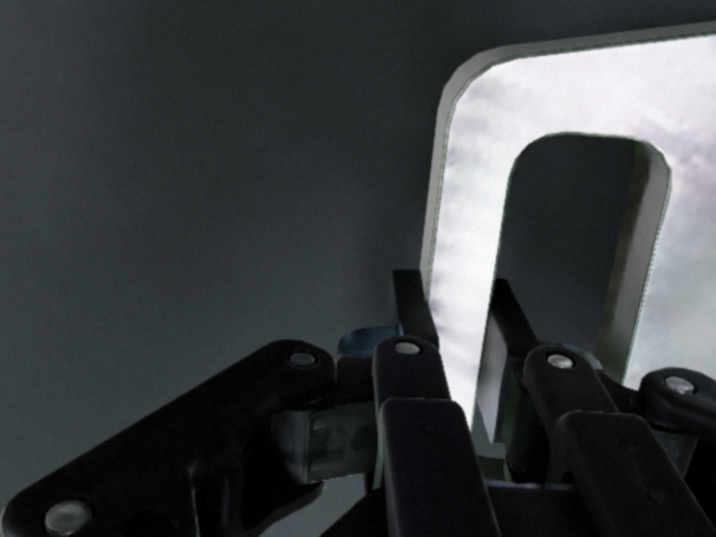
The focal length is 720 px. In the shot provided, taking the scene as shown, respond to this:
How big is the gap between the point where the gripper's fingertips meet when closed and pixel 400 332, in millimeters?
33

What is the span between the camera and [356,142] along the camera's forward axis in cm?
23.5

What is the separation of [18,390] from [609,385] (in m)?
0.263

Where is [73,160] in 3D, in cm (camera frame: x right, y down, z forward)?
(-10.6, -4.0, 26.5)

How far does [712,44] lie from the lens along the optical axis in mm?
133

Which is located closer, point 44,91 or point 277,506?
point 277,506

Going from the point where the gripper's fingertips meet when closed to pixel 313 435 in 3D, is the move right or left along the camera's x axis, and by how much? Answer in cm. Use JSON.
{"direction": "left", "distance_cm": 2.7}

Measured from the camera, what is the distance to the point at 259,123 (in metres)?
0.242

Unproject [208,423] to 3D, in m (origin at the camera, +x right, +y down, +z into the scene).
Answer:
(-0.021, 0.022, 0.102)

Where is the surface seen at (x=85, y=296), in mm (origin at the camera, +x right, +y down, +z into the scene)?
(-109, 11, 283)

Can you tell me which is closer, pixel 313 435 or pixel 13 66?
pixel 313 435

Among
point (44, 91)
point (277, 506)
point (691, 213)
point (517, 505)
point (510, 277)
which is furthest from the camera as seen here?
point (44, 91)

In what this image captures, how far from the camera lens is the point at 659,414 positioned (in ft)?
0.400

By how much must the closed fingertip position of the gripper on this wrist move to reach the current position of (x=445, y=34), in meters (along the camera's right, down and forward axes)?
(0.006, -0.081, 0.044)

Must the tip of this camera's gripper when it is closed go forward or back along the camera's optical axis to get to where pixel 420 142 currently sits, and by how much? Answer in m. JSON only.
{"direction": "forward", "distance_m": 0.056}

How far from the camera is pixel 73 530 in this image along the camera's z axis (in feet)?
0.266

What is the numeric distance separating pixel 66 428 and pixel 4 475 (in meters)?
0.050

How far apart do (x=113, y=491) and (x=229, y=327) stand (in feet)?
0.604

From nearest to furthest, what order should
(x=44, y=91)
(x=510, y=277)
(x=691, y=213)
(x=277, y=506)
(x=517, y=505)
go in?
(x=517, y=505) < (x=277, y=506) < (x=691, y=213) < (x=510, y=277) < (x=44, y=91)

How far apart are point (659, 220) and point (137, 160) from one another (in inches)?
7.15

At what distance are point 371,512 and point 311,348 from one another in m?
0.038

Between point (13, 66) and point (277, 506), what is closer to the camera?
point (277, 506)

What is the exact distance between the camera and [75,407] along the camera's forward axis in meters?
0.303

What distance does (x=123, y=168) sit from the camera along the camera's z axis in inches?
10.26

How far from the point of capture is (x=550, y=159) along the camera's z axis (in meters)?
0.222

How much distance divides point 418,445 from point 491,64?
0.247 feet

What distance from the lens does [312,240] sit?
0.250m
